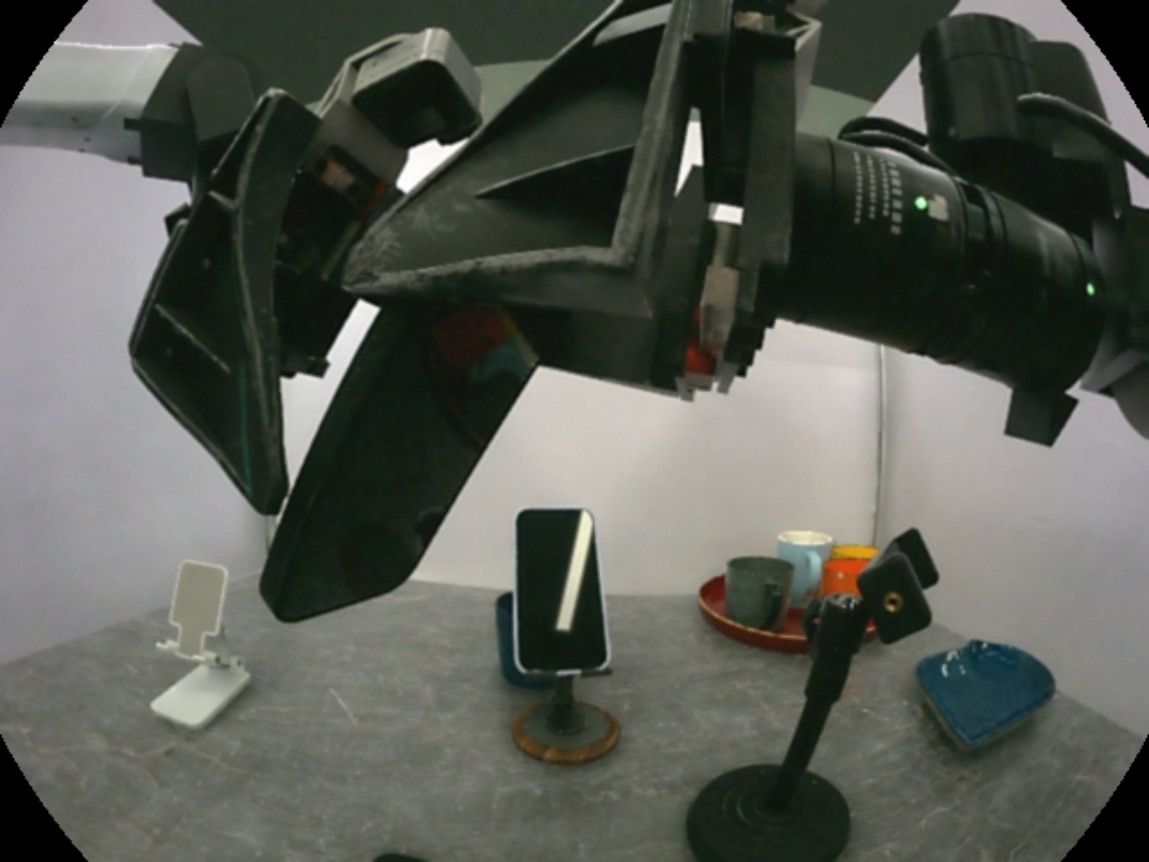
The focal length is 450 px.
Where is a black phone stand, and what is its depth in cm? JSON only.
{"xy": [794, 809], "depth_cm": 18.5}
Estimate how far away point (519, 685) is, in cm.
39.6
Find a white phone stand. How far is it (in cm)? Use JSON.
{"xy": [207, 686], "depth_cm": 27.4}
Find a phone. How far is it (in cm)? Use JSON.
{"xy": [552, 640], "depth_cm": 32.5}
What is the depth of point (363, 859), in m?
0.157
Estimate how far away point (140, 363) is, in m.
0.094
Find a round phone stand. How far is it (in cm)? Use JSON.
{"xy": [543, 726], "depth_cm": 32.1}
